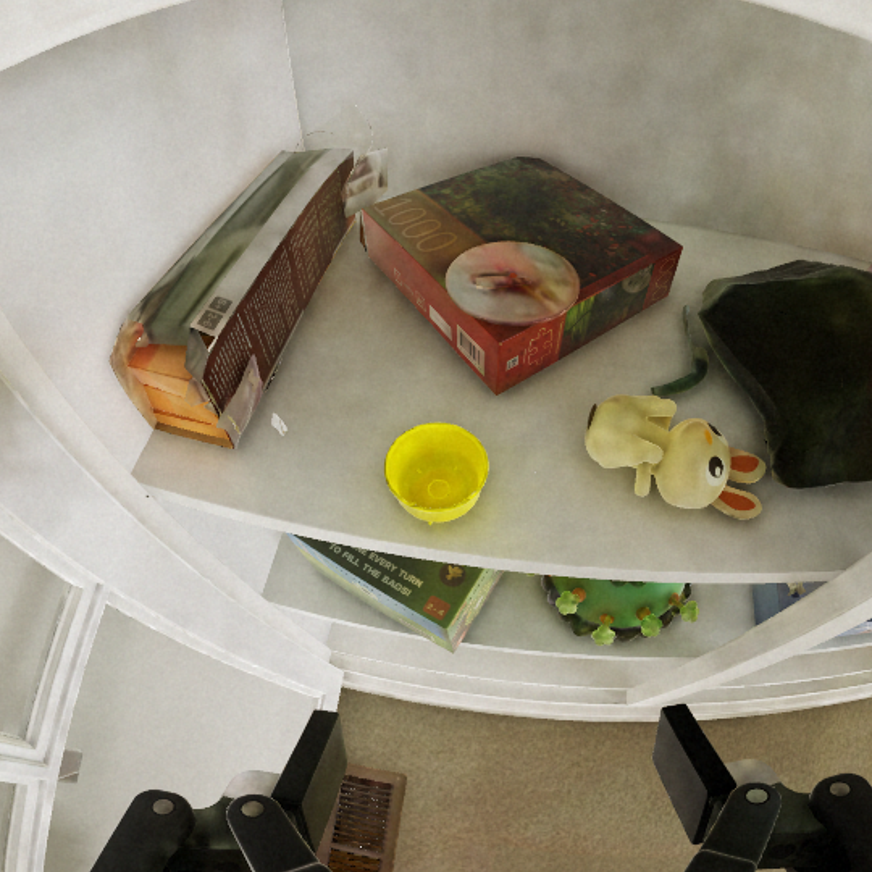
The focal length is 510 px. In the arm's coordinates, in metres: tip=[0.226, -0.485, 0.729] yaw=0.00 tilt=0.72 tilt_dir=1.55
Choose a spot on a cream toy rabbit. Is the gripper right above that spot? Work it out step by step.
Cream toy rabbit: at (683, 473)
Where the gripper would land: (478, 739)
Offset right in the image ≈ 0.114 m
Offset up in the image ≈ 0.133 m
Image right, in the arm's axes = (cos(yaw), sin(yaw)) = (cos(0.00), sin(0.00)) = (1.000, 0.000)
Image up, in the arm's axes = (-sin(yaw), cos(yaw)) = (0.000, 1.000)
Move = offset right × image right + offset up × image up = 0.114 × (1.000, 0.000) + 0.133 × (0.000, 1.000) = (0.114, 0.133) m
New position = tip + move = (0.226, -0.485) + (0.114, 0.133) = (0.340, -0.352) m
Distance to move = √(0.114² + 0.133²) = 0.175 m
Lined up (within 0.02 m)? 0.175 ≥ 0.02, so no
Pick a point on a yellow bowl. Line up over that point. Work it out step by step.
Yellow bowl: at (427, 461)
Where the gripper would land: (478, 739)
Offset right in the image ≈ -0.038 m
Offset up in the image ≈ 0.162 m
Image right, in the arm's axes = (cos(yaw), sin(yaw)) = (cos(0.00), sin(0.00)) = (1.000, 0.000)
Image up, in the arm's axes = (-sin(yaw), cos(yaw)) = (0.000, 1.000)
Move = offset right × image right + offset up × image up = -0.038 × (1.000, 0.000) + 0.162 × (0.000, 1.000) = (-0.038, 0.162) m
New position = tip + move = (0.226, -0.485) + (-0.038, 0.162) = (0.188, -0.323) m
Distance to move = √((-0.038)² + 0.162²) = 0.166 m
Lined up before the move (within 0.02 m)? 0.166 ≥ 0.02, so no
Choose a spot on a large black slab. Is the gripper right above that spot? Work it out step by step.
Large black slab: at (830, 381)
Where the gripper would land: (478, 739)
Offset right in the image ≈ 0.229 m
Offset up in the image ≈ 0.177 m
Image right, in the arm's axes = (cos(yaw), sin(yaw)) = (cos(0.00), sin(0.00)) = (1.000, 0.000)
Image up, in the arm's axes = (-sin(yaw), cos(yaw)) = (0.000, 1.000)
Move = offset right × image right + offset up × image up = 0.229 × (1.000, 0.000) + 0.177 × (0.000, 1.000) = (0.229, 0.177) m
New position = tip + move = (0.226, -0.485) + (0.229, 0.177) = (0.455, -0.308) m
Distance to move = √(0.229² + 0.177²) = 0.289 m
Lined up (within 0.02 m)? 0.289 ≥ 0.02, so no
